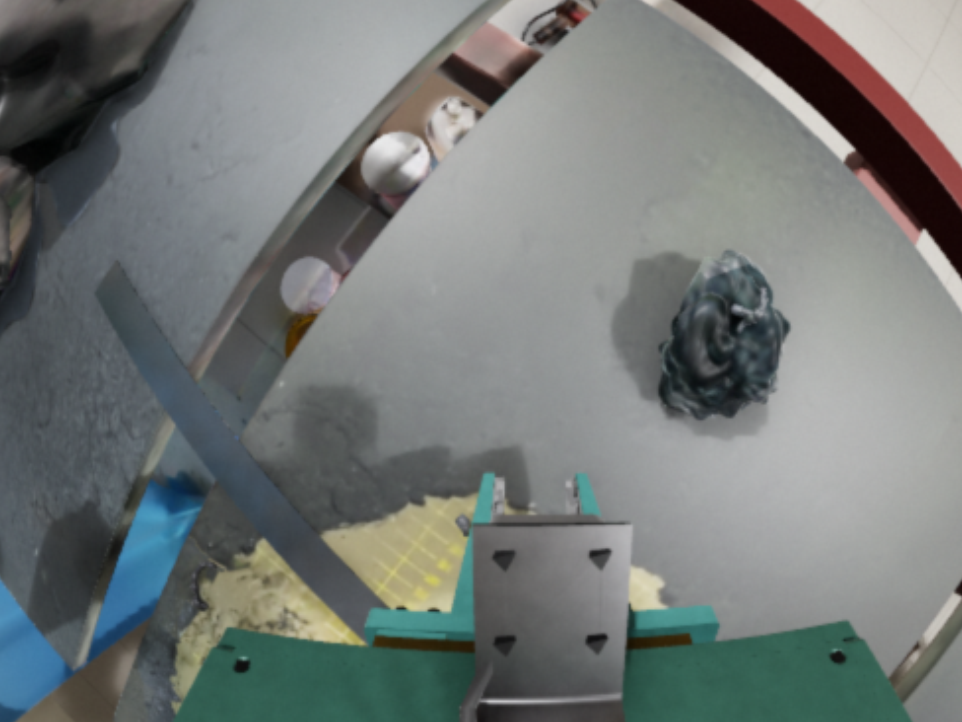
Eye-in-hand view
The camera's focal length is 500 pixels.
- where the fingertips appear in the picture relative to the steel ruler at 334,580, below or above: Above.
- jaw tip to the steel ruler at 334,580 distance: 0.115 metres.
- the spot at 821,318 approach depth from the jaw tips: 0.057 metres.
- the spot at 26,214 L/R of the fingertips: Left.
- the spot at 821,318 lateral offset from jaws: Right: 0.142 metres.
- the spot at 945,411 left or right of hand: Right.
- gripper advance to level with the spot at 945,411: 0.042 metres.
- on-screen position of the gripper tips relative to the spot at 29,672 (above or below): Above.
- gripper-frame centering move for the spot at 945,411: Right: 0.241 metres / up: 0.020 metres.
